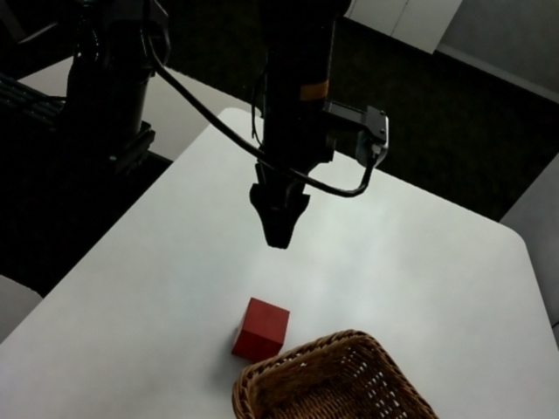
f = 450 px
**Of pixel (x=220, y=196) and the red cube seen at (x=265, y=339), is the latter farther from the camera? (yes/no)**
no

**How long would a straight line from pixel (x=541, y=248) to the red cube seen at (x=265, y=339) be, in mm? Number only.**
705

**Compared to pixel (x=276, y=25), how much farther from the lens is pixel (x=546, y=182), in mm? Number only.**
650

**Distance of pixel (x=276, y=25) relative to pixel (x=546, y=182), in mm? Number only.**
894

